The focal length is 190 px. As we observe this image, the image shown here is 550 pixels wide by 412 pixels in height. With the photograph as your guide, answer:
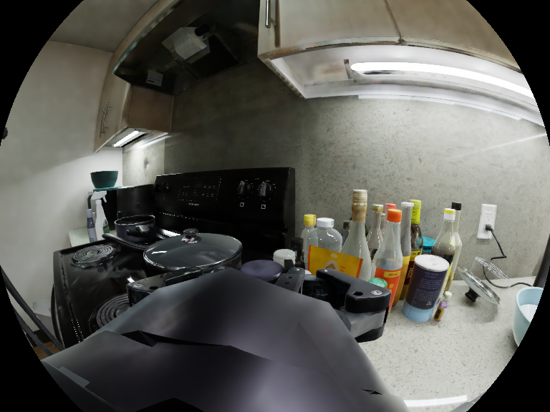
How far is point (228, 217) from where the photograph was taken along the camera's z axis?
2.082ft

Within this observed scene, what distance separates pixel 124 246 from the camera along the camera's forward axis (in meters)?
0.415

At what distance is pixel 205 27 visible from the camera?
1.537 ft

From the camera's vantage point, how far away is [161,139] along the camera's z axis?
96.1 cm

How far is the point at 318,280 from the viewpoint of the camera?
0.119 m

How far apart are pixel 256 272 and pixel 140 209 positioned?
1.045 meters

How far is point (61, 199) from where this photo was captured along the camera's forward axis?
0.806 m

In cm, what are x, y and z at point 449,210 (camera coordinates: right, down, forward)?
(40.7, 1.1, 32.4)

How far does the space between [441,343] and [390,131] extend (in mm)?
565

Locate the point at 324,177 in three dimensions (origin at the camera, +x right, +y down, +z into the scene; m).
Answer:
(0.156, -0.091, 0.590)

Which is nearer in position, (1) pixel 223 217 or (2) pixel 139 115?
(1) pixel 223 217

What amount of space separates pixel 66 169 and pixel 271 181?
158.7 centimetres

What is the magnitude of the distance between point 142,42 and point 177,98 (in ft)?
1.468

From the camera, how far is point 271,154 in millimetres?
662

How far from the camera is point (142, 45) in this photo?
1.444 ft

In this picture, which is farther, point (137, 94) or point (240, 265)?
point (137, 94)

